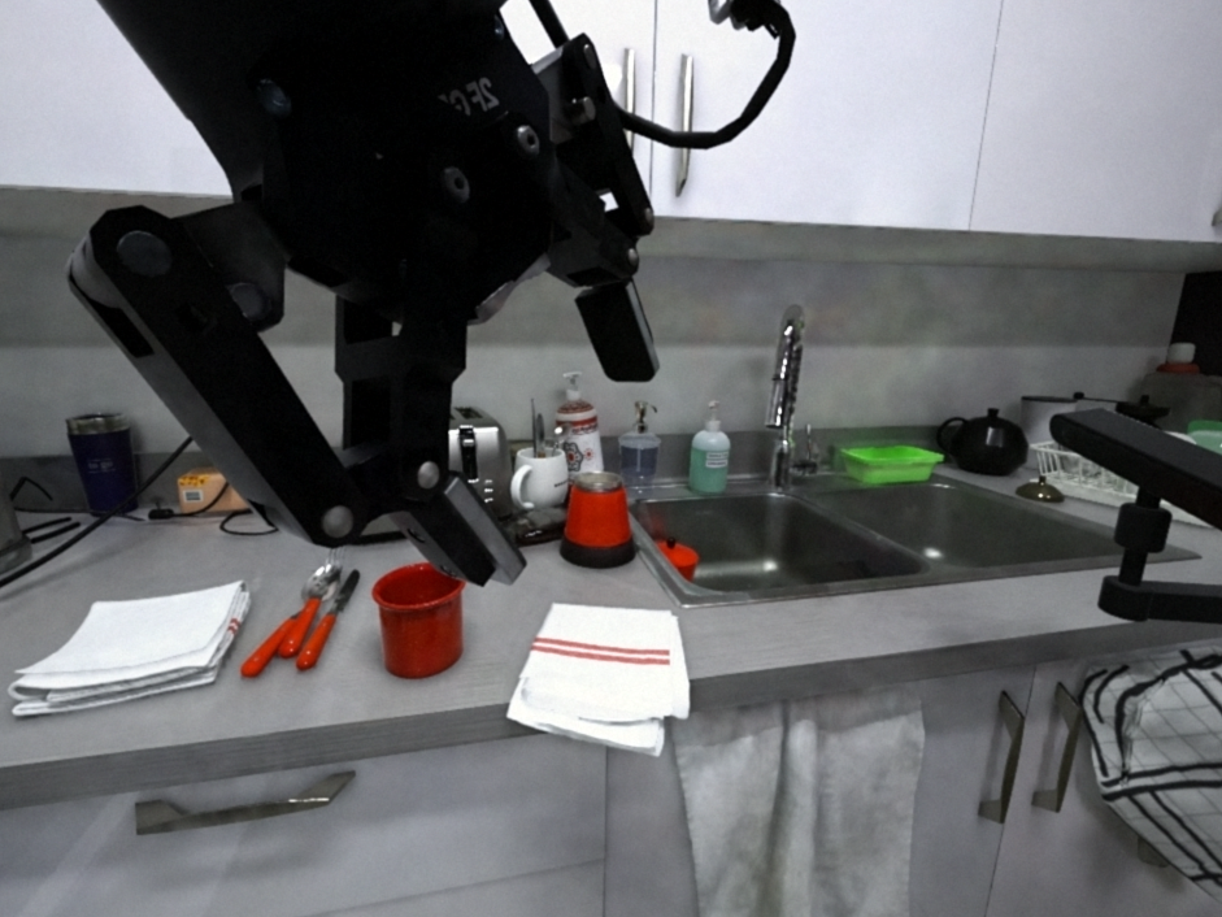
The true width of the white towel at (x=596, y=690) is 158 mm.
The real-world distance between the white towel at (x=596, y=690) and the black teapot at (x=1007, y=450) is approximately 1205 mm.
